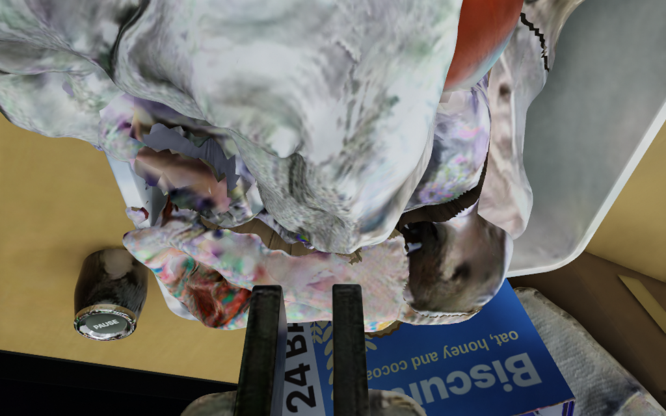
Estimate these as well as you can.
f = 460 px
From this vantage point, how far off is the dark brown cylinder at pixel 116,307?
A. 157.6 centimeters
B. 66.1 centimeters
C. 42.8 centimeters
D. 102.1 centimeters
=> C
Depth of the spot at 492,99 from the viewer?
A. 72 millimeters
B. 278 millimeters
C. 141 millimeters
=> B
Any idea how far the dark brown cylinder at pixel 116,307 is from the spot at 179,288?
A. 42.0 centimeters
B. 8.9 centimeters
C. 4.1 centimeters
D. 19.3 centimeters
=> D
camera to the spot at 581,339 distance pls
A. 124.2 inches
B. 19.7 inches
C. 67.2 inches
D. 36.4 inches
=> B
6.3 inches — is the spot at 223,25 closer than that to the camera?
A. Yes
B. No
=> A
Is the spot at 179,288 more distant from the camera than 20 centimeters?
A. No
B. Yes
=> B
